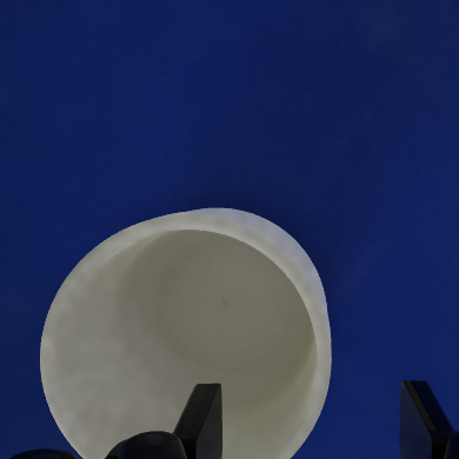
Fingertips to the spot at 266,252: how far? That's about 47 millimetres.
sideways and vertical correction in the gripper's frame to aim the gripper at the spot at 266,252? Move the gripper 13 millimetres left and 43 millimetres up.
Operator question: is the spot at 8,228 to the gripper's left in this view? Yes.
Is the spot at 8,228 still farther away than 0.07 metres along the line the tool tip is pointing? Yes.
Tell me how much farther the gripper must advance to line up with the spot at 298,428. 15 millimetres ahead.
